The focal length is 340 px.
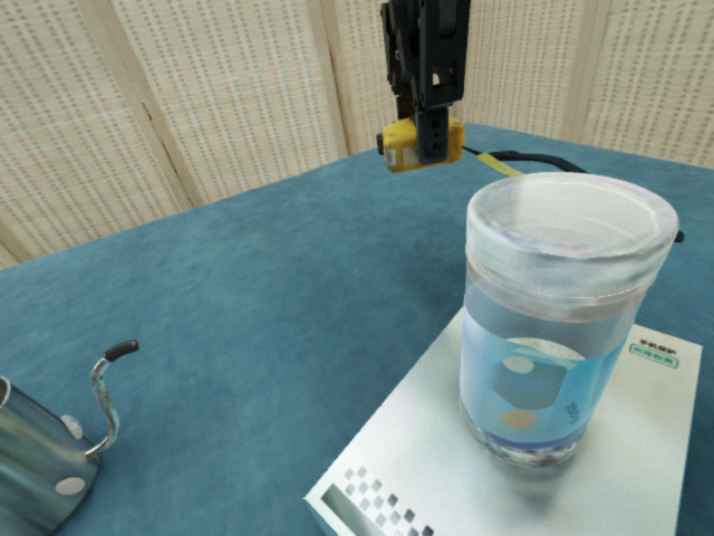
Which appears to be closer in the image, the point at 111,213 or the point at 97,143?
the point at 97,143

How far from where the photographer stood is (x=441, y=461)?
0.510 ft

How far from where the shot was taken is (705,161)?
2.237 ft

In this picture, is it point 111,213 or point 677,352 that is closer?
point 677,352

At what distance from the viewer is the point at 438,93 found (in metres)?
0.209

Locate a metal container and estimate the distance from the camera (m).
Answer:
(36, 458), 0.189 m

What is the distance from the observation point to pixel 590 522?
13.0 cm

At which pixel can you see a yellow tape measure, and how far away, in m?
[404,140], 0.254 m

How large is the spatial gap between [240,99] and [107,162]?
390 millimetres

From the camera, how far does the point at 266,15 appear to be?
808 millimetres

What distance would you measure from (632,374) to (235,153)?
3.274ft

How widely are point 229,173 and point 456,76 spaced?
912mm

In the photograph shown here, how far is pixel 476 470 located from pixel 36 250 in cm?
126.0

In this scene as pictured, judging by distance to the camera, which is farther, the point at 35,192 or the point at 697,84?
the point at 35,192

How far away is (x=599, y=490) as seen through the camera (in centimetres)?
13.8

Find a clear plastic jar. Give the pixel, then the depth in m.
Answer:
(532, 385), 0.116 m

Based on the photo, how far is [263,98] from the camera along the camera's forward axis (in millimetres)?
900

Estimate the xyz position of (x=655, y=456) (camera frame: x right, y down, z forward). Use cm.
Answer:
(12.6, 8.0, 14.5)

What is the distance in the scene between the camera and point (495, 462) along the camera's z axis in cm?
15.2

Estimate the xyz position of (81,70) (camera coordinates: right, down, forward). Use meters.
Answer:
(-0.646, -0.462, 0.802)
